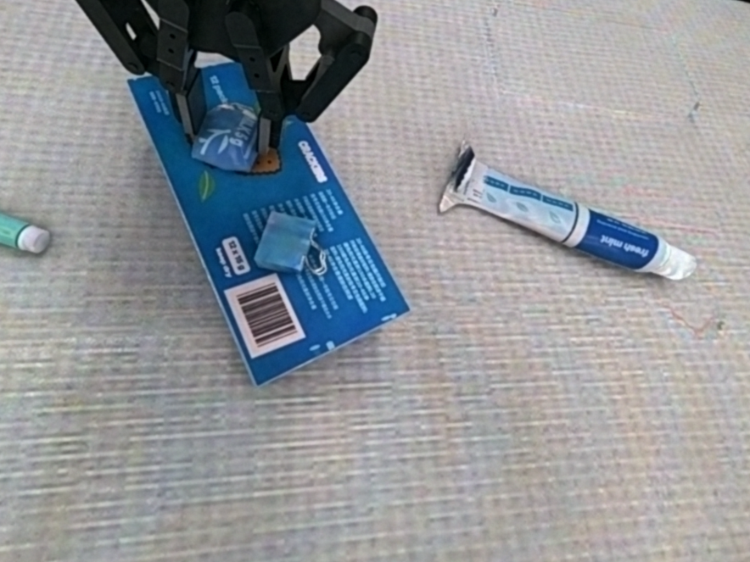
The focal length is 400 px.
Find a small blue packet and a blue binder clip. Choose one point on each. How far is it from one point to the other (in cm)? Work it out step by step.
Small blue packet: pixel (215, 141), depth: about 24.2 cm
Blue binder clip: pixel (280, 244), depth: about 22.2 cm
Difference in the image plane: about 7.5 cm
Depth difference = 24.2 - 22.2 = 2.0 cm
Distance = sqrt(difference in the image plane^2 + depth difference^2) = sqrt(7.5^2 + 2.0^2) = 7.8 cm
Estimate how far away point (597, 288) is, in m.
0.323
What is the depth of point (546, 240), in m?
0.333
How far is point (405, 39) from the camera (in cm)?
40.3
